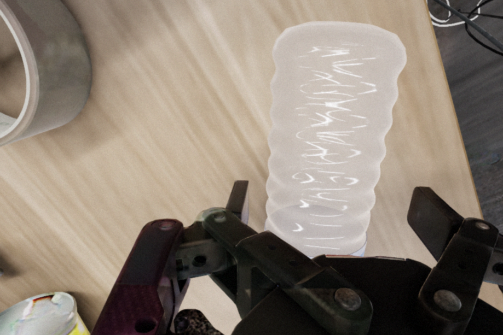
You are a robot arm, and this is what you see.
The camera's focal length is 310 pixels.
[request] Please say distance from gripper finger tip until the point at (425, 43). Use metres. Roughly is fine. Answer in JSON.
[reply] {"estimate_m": 0.10}
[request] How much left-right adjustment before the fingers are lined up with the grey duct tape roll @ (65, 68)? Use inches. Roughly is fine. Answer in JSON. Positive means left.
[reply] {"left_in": 5}
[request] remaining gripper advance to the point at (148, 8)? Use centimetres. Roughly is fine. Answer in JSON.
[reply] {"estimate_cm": 3}
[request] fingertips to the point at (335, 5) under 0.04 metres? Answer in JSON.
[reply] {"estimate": false}
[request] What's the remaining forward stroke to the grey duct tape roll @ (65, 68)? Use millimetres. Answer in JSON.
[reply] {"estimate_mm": 8}
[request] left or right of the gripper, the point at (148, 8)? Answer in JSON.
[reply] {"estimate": "left"}
